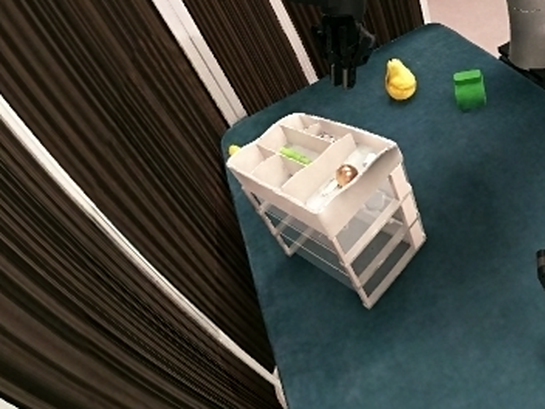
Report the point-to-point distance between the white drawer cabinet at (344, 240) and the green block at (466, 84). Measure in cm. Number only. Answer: 50.8
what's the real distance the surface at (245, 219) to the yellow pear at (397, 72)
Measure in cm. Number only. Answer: 46.3
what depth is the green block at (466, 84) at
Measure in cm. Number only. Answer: 85.3
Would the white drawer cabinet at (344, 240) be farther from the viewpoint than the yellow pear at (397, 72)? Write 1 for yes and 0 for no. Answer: 0
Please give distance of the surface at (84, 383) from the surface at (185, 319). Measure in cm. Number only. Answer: 55.1
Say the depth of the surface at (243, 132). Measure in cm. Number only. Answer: 117.5
